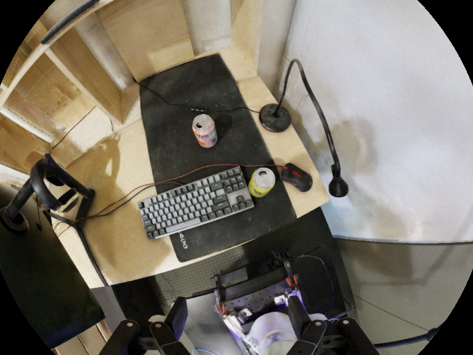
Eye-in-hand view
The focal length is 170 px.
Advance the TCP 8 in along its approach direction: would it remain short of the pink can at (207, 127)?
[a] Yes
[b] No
[a]
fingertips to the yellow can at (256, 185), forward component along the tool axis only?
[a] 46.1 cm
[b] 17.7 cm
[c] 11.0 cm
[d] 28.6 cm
[d]
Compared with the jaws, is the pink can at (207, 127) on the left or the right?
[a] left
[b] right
[a]
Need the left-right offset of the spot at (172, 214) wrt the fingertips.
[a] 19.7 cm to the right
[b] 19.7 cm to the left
[b]
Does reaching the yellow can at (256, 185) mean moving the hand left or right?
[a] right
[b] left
[a]
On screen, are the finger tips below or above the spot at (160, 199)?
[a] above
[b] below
[b]
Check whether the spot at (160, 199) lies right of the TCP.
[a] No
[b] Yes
[a]
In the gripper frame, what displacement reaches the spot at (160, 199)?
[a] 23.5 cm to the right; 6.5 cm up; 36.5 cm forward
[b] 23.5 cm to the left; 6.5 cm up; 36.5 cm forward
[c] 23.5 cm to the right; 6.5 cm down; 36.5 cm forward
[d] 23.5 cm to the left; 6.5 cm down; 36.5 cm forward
[b]
